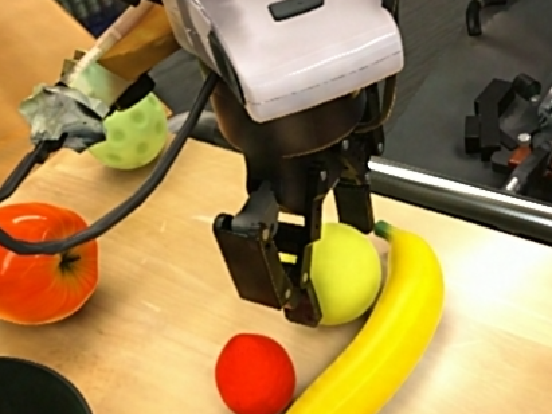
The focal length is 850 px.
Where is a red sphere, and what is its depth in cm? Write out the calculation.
Position in the image: (250, 358)
Opposite edges: (214, 376), (295, 376)
Span in pixels = 295 − 214 = 81 px
True span ≈ 4.4 cm
Depth = focal length × true span ÷ span in pixels = 850 × 4.4 ÷ 81 = 46.2 cm
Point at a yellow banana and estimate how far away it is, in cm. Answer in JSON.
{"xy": [392, 325], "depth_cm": 46.9}
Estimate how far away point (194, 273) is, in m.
0.572
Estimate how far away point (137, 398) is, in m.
0.503
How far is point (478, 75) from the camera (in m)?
0.959
